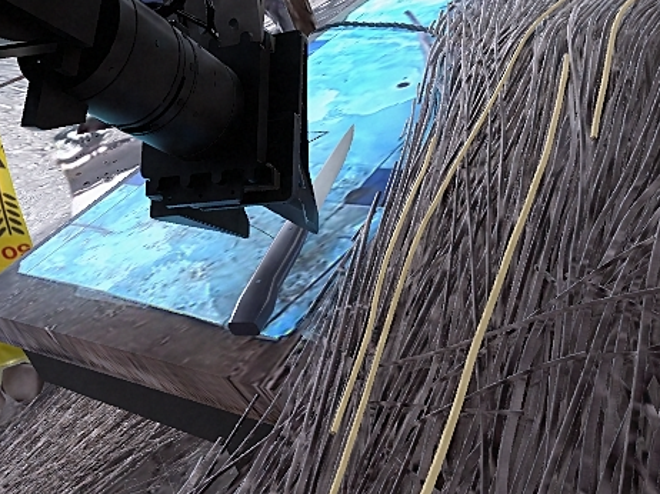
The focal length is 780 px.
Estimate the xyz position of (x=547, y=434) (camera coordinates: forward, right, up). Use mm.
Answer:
(293, 82, -71)

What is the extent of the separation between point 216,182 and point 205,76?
5.9 cm

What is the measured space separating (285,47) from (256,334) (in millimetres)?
163

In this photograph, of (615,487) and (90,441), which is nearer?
(615,487)

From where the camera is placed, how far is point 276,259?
489 millimetres

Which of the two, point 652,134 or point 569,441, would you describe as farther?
point 652,134

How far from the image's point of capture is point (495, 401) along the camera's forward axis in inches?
12.77

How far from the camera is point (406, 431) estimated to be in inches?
13.32

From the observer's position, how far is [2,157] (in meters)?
1.537

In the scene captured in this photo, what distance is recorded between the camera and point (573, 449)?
0.291 meters

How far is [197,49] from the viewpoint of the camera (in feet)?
1.261

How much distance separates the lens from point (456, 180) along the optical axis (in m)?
0.492

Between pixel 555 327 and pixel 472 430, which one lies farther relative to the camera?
pixel 555 327

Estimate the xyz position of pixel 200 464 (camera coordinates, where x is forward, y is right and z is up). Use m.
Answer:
(0.378, -0.063, -0.106)

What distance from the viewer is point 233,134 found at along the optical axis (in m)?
0.415

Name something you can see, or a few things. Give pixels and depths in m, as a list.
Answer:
- knife (280, 251): 0.494 m

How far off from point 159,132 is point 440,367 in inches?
6.96
